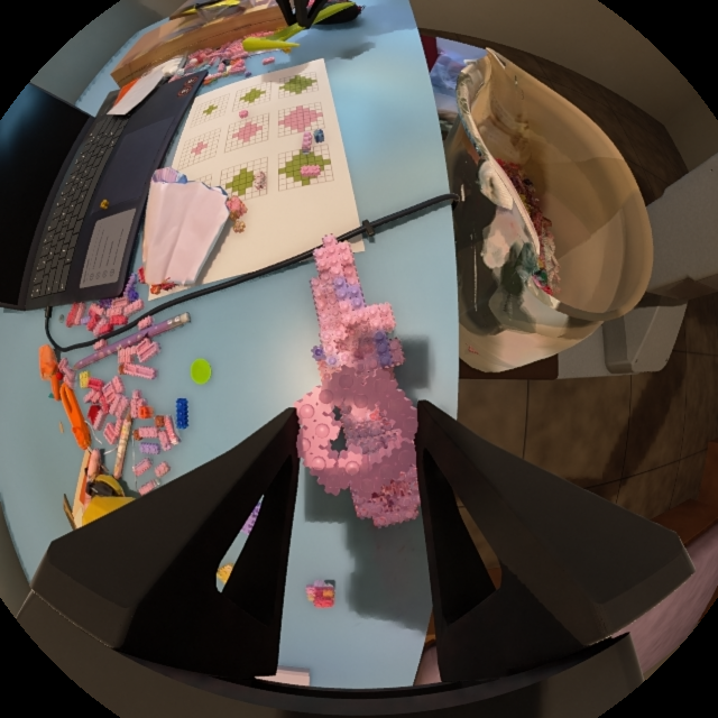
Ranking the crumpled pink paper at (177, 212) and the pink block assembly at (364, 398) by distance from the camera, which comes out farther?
The crumpled pink paper
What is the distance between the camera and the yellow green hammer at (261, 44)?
6.3 inches
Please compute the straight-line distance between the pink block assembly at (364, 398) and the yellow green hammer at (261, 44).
13.4 inches
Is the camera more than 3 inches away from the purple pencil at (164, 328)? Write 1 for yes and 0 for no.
1
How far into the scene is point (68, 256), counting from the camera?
8.1 inches
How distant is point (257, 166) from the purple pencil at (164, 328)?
6.3 inches
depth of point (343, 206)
8.3 inches
